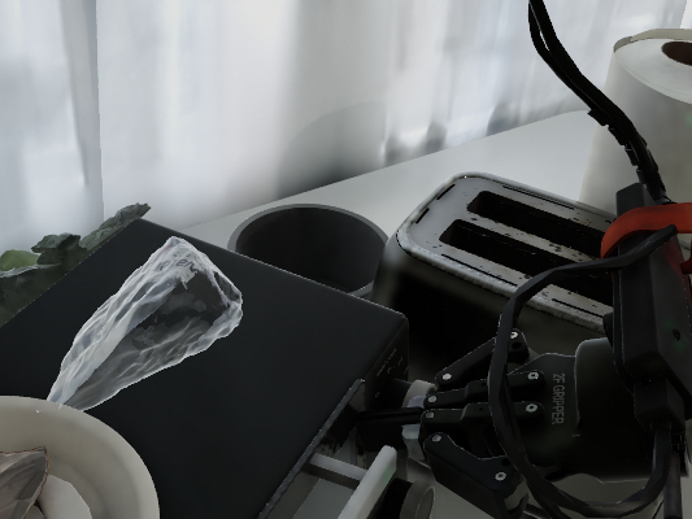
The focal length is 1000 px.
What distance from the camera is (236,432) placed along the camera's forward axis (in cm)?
53.1

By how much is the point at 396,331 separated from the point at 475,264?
121 mm

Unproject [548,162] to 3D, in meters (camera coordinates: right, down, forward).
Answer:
(0.240, -0.114, 1.188)

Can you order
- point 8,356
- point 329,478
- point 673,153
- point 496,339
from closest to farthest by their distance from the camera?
point 496,339, point 329,478, point 8,356, point 673,153

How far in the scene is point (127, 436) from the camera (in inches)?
20.58

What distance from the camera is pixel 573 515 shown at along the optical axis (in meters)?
0.728

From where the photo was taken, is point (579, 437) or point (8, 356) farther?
point (8, 356)

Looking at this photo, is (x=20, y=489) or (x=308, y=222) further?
(x=308, y=222)

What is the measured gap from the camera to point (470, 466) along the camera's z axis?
0.508 m

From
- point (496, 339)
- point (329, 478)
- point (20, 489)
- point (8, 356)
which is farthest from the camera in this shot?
point (8, 356)

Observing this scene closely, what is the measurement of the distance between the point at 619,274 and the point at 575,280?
27.1cm

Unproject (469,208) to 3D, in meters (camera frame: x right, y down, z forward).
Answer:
(0.095, -0.040, 0.774)

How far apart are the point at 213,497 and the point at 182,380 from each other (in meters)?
0.085

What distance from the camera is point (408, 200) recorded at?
3.605ft

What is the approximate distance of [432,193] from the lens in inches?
30.40

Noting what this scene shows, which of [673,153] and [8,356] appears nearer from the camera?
[8,356]

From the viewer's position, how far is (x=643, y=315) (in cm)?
42.3

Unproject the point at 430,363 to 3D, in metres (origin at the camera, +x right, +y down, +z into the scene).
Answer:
(0.062, 0.076, 0.732)

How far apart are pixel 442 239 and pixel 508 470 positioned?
27.0 cm

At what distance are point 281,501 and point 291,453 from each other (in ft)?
0.102

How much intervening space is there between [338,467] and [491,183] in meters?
0.346

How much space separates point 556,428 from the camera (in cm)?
51.4

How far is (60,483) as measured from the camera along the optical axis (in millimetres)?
475
